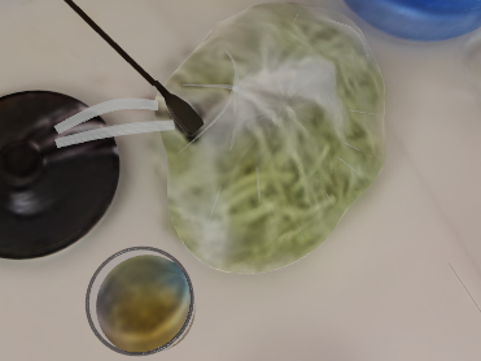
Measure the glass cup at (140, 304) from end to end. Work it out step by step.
Real span ≈ 6.8 cm
Edge pixels: (140, 246), (140, 355)
Apparent span = 355 − 246 = 109 px
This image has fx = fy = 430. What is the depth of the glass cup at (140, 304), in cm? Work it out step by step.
Distance from the camera = focal length × real span ÷ apparent span = 430 × 6.8 ÷ 109 = 26.8 cm
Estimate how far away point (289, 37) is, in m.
0.364
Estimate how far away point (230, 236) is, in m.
0.335
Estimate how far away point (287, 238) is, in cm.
34.4
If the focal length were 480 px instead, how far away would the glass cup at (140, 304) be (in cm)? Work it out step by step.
Distance from the camera = focal length × real span ÷ apparent span = 480 × 6.8 ÷ 109 = 29.9 cm
